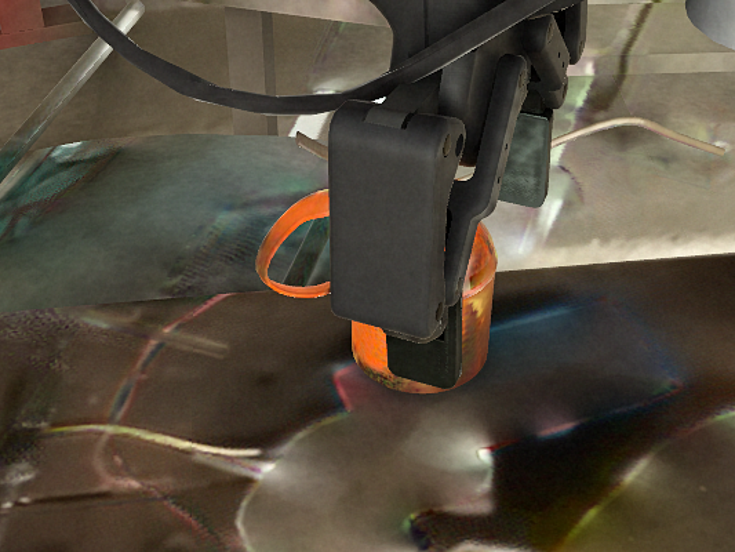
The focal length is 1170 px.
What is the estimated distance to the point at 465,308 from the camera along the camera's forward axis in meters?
0.55

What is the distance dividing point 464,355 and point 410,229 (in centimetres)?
30.0

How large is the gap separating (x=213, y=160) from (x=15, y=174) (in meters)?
0.18

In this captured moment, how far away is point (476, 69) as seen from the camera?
292mm

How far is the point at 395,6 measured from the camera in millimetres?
284

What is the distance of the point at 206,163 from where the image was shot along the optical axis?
3.282ft

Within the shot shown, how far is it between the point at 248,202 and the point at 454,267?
0.65 metres

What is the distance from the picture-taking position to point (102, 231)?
2.972 feet

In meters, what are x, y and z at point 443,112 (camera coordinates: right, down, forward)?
(0.019, -0.041, 0.291)

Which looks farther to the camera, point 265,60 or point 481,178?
point 265,60

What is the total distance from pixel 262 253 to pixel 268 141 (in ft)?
1.58

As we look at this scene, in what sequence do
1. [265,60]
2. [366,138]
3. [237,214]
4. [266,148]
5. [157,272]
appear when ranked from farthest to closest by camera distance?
1. [265,60]
2. [266,148]
3. [237,214]
4. [157,272]
5. [366,138]

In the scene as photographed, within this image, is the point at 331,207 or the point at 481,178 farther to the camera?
the point at 481,178

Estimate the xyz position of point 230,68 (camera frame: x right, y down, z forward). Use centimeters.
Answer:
(-14.6, -22.2, 125.0)

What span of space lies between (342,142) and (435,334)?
7.1cm

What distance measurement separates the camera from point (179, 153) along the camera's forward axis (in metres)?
1.02

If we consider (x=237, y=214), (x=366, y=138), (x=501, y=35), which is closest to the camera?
(x=366, y=138)

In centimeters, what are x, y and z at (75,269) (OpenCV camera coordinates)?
(-21.8, -0.5, 87.1)

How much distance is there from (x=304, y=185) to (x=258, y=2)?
0.23 meters

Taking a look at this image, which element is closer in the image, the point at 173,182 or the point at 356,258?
the point at 356,258

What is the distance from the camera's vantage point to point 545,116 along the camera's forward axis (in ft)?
1.26

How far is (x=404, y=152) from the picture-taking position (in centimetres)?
26.7

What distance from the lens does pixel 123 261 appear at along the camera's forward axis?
2.871 feet
